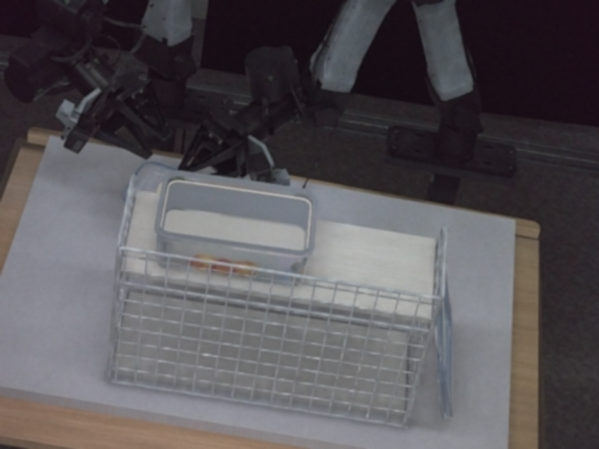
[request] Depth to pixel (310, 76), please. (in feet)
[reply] 7.6 feet.
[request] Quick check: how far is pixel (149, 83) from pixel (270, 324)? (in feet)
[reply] 1.2 feet.
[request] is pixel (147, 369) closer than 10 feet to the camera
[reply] Yes.
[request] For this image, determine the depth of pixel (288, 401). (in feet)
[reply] 6.8 feet.
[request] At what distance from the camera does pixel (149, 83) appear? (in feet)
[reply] 7.1 feet.
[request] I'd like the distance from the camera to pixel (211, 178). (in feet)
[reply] 6.5 feet.
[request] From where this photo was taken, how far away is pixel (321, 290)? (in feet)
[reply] 6.4 feet.
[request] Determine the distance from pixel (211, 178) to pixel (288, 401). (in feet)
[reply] 1.0 feet.
